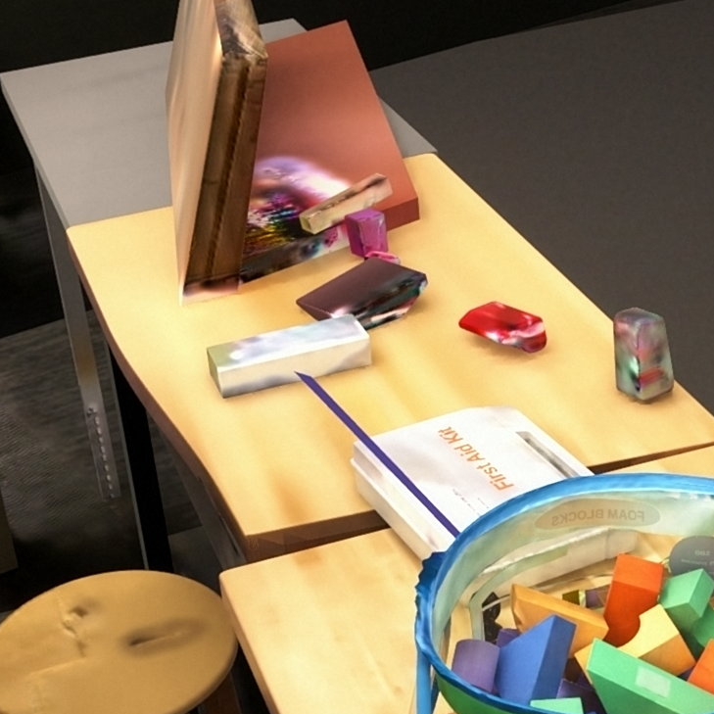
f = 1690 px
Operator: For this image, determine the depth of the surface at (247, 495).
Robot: The surface at (247, 495) sits about 1.85 m away.
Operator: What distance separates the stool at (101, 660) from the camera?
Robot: Estimated at 2.14 m.
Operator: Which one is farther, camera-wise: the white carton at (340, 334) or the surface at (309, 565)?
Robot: Probably the white carton at (340, 334).
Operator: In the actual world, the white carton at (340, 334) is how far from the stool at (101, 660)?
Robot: Somewhere around 0.52 m.
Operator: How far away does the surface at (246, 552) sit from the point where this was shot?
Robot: 1.80 m, roughly.
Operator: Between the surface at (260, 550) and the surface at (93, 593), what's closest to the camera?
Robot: The surface at (260, 550).
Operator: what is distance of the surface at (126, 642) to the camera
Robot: It's about 2.16 m away.
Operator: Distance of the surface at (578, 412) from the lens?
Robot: The camera is 1.94 m from the surface at (578, 412).
